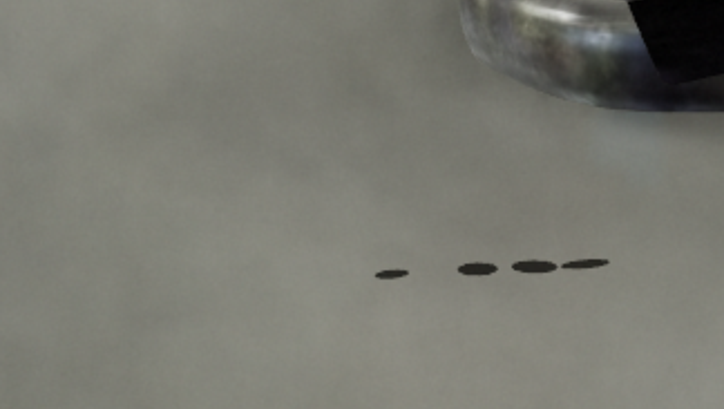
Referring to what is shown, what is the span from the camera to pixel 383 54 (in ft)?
1.290

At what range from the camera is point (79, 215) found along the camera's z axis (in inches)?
16.88

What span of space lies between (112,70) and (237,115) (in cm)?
3.2

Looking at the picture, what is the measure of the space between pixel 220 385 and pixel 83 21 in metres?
0.105

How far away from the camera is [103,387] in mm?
452

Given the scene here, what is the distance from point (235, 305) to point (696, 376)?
0.121 metres

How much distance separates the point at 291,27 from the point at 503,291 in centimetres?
8.6

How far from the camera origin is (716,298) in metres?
0.406

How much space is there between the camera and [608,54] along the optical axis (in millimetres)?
320

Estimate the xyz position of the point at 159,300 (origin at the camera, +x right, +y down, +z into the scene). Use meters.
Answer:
(-0.052, 0.025, 0.436)

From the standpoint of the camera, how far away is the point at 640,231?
401 millimetres

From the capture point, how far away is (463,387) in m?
0.431

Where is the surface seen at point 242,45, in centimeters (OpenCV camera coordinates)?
(-2.9, -3.8, 39.9)

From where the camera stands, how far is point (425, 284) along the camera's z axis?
419mm

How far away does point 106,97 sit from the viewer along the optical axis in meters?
0.412

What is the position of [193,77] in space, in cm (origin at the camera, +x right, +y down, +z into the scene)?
(-4.1, -3.1, 40.5)

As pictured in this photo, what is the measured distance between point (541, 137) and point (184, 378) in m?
0.121
